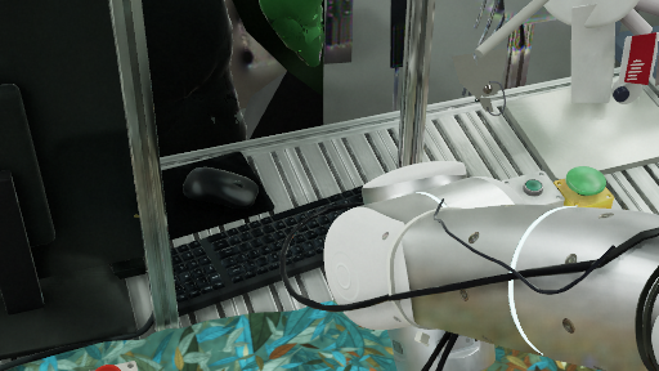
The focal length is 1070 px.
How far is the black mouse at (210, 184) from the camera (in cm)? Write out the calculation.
Actual size ≈ 11.2 cm
Endpoints: (185, 179), (257, 195)
Size in pixels = √((257 − 185)² + (195 − 179)²) = 74 px
Depth = focal length × actual size / size in pixels = 1070 × 11.2 / 74 = 161.9 cm
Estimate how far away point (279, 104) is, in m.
2.766
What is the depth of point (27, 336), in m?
1.426
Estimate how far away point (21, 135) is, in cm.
128.9
